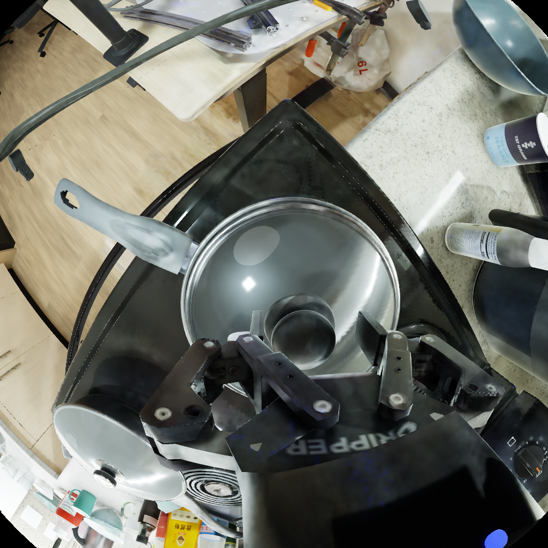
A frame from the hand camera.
is the cooking pot at [131, 231] nearer to camera compared to the salt canister at [524, 143]
Return JSON. Answer: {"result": true}
Check if the spot at [364, 104] is closer to camera than the spot at [213, 223]. Return JSON. Answer: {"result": false}
Could you check which is nearer to the camera, the spot at [243, 80] or the spot at [209, 107]? Return JSON. Answer: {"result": "spot at [243, 80]"}
From this vantage point, how far off is the spot at [251, 45], in cm? Return JSON. Answer: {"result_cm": 30.9}
Relative to the camera, is the spot at [244, 38] nearer than the spot at [223, 118]? Return JSON. Answer: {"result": true}
